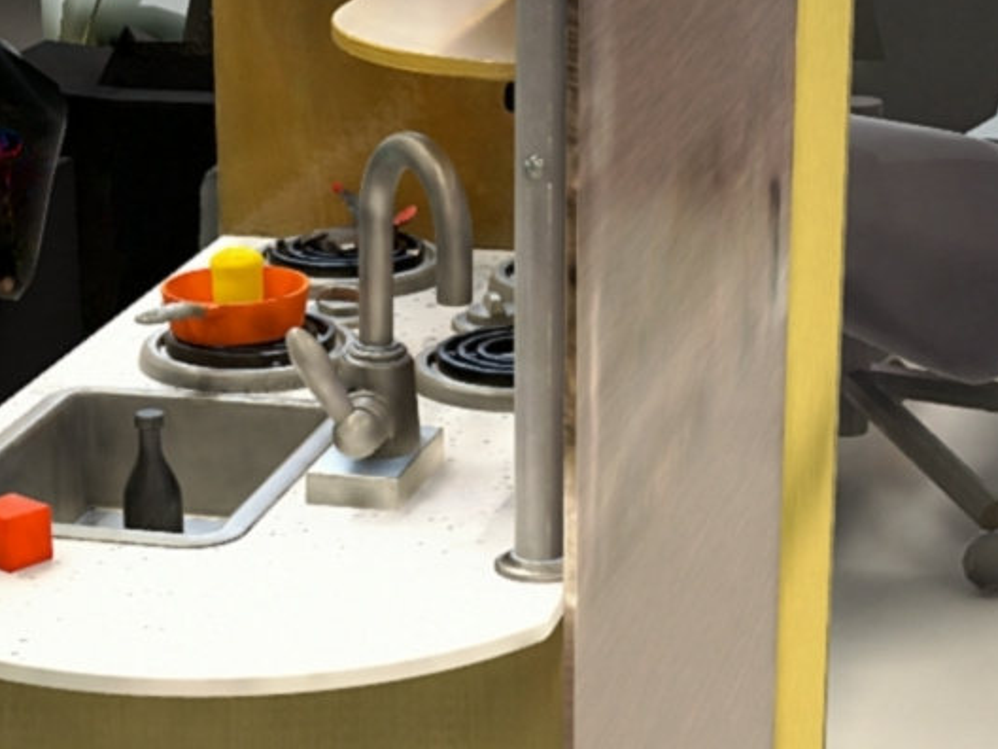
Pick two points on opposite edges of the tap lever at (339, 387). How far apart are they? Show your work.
Real size ≈ 6.6 cm
Endpoints: (313, 337), (373, 451)
Apparent size = √((373 − 313)² + (451 − 337)²) = 129 px
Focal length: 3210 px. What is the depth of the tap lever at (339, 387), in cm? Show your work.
Distance = focal length × real size ÷ apparent size = 3210 × 6.6 ÷ 129 = 164.2 cm
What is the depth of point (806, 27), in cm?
210.1
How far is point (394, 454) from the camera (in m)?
1.68
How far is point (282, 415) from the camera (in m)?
1.83
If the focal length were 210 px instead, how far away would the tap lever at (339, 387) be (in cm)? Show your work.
Distance = focal length × real size ÷ apparent size = 210 × 6.6 ÷ 129 = 10.7 cm
